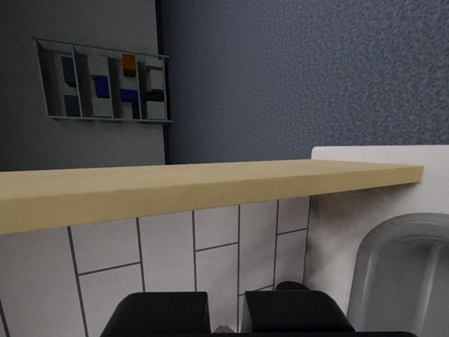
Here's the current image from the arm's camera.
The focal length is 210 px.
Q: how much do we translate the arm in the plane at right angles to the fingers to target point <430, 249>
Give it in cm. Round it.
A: 16 centimetres right, 4 centimetres up
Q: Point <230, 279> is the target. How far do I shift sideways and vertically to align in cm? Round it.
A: 1 centimetre right, 1 centimetre up
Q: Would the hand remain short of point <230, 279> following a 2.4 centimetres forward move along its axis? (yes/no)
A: yes
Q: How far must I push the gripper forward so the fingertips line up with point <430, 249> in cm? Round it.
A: ~4 centimetres
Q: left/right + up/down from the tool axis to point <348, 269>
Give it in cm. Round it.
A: 10 centimetres right, 3 centimetres up
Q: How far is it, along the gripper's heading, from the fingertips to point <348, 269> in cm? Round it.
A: ~3 centimetres
